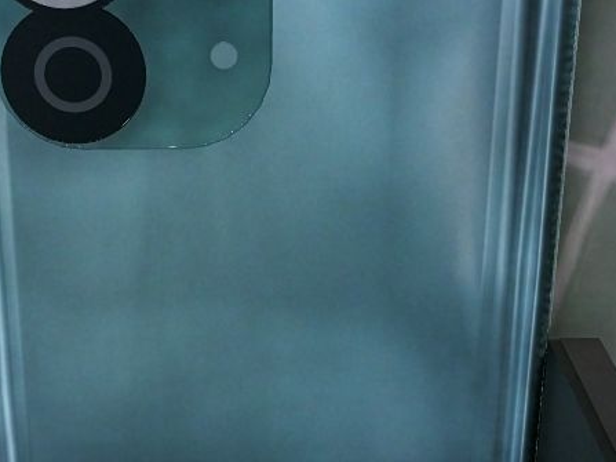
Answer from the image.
**Question:** Depth to the spot at pixel (15, 75), please. I need it in millimetres. Leave out the unit.
**Answer:** 142

**Question:** Depth reading at the spot at pixel (236, 349), in millimetres? Leave out the unit.
**Answer:** 157

**Question:** The spot at pixel (294, 202) and the spot at pixel (215, 51): distance, in millimetres? Leave out the unit.
**Answer:** 20

**Question:** At what distance from the camera does the spot at pixel (135, 193) appear, in millimetres? Leave out the unit.
**Answer:** 149

**Question:** If I'm looking through this camera, how far away is the spot at pixel (77, 359), in millimetres? Leave out the unit.
**Answer:** 157

**Question:** What's the depth of the spot at pixel (62, 101) in this frame, in millimetres? Leave out the unit.
**Answer:** 143

**Question:** Estimate, in the real 3D scene, the distance from the spot at pixel (62, 101) to the spot at pixel (236, 349). I need it in millimetres. Leave out the unit.
**Answer:** 38

